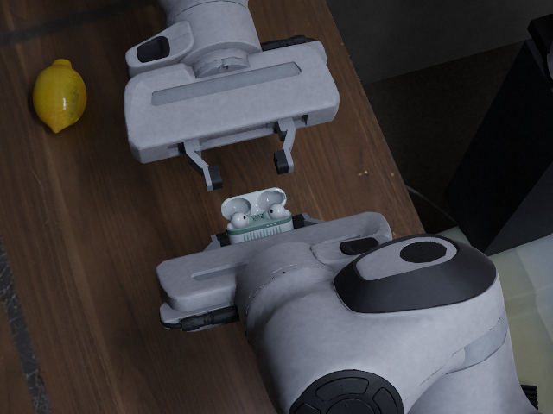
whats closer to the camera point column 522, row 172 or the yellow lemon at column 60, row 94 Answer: It looks like the yellow lemon at column 60, row 94 is nearer.
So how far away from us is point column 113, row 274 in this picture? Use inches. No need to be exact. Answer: Depth: 42in.
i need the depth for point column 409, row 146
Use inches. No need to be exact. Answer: The depth is 83in.
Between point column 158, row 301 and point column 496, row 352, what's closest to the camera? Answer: Point column 496, row 352 is closer to the camera.
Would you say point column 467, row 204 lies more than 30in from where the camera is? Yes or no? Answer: yes
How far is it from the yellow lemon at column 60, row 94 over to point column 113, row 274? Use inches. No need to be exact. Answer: Just about 9in.
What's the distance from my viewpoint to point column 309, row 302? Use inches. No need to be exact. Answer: 25in, roughly.
